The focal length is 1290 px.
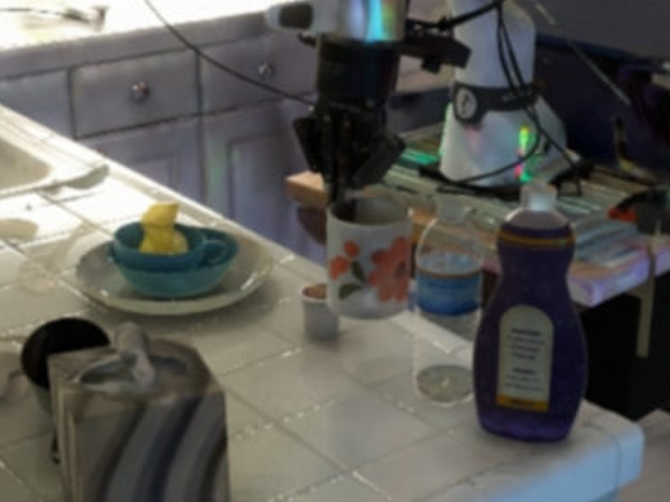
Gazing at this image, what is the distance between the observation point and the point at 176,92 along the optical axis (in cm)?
283.5

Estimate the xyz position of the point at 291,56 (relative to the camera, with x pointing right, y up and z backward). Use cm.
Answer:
(-9.8, 44.5, -299.4)

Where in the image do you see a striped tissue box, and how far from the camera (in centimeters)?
[127,439], 95.4 centimeters

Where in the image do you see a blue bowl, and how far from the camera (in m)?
(194,284), 1.405 m

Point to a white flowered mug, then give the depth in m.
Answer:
(358, 291), 1.238 m

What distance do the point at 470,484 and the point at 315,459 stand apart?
140 mm

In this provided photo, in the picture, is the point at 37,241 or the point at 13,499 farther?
the point at 37,241

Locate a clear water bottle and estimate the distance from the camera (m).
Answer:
(446,324), 1.171 m

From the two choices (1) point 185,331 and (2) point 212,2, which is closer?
(1) point 185,331

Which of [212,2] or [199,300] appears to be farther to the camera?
[212,2]

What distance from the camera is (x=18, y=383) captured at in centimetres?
125.6

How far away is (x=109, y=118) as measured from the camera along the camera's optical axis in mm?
2754

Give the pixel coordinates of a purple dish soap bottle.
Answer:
(546,356)

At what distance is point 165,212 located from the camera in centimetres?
147.1

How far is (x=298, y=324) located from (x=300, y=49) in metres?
1.707

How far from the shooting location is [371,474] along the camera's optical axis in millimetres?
1100

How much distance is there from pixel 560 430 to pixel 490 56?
76.3 centimetres

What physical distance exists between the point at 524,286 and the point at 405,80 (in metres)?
2.186

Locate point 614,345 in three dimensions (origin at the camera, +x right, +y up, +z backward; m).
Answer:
(0.440, -0.149, -2.005)

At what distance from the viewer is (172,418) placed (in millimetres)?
961

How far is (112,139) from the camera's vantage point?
2.775 m

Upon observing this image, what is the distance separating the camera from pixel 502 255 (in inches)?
42.83
